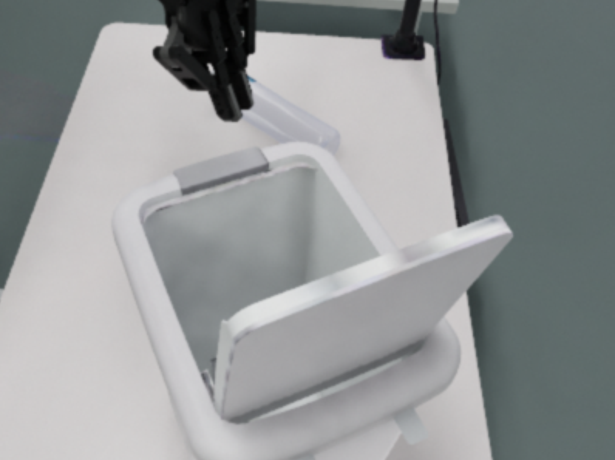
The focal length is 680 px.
Prompt: Looking at this photo, is the white trash can at (326, 318) or the spot at (8, 99) farther from where the picture was taken?
Response: the spot at (8, 99)

Prompt: How much farther from the camera is the spot at (210, 357) than the spot at (323, 212) in centimetres?
Response: 15.0cm

Prompt: How much further from the camera does the spot at (3, 107) appear to be than the spot at (268, 229) in centimetres?
Response: 148.7cm

Prompt: Depth comparison between the spot at (444, 50) and the spot at (572, 445): which is farther?
Response: the spot at (444, 50)

Prompt: What's the distance between the white trash can at (326, 318) and the spot at (210, 357) in centimetres?
Response: 44.2cm

